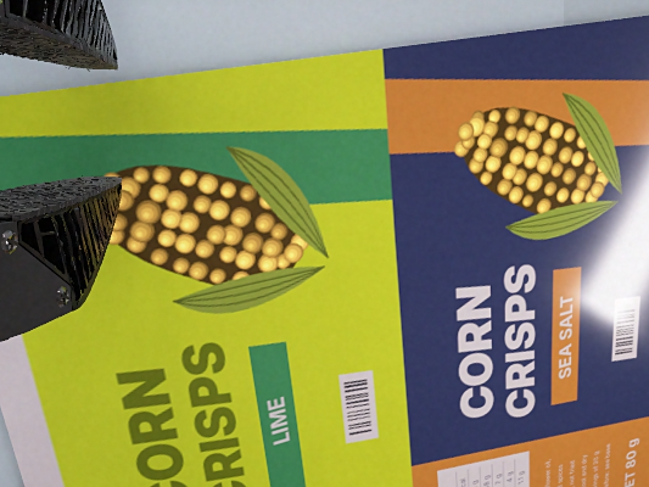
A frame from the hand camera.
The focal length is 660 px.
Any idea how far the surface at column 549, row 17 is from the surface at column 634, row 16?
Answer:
4.7 centimeters
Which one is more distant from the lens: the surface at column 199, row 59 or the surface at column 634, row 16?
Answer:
the surface at column 634, row 16
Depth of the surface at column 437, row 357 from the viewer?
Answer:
31.3 centimeters
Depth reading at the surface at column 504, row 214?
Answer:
30.3 centimeters
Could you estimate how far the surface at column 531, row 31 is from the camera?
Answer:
28.1 centimeters
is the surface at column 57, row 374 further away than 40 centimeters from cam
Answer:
no
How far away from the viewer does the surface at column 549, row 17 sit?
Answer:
28.6 centimeters
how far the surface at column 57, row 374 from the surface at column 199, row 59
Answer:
13.0 centimeters
